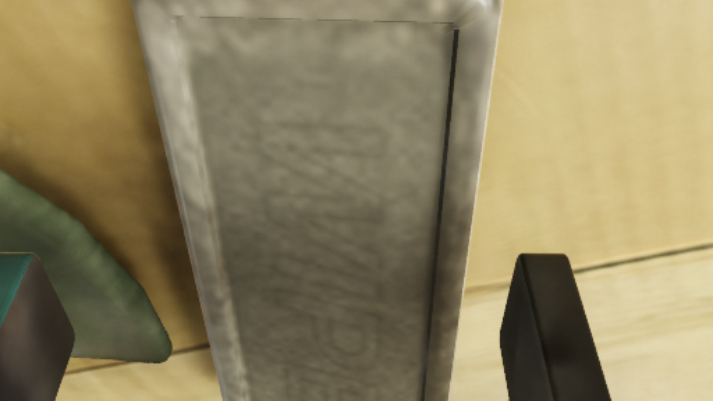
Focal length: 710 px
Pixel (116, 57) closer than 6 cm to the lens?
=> No.
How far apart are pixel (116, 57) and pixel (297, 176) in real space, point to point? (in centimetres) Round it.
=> 5 cm.
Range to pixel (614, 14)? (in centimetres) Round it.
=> 12 cm.
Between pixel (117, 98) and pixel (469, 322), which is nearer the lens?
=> Pixel (117, 98).
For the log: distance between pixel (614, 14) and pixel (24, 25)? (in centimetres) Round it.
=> 10 cm.
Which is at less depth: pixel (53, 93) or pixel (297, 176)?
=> Pixel (297, 176).
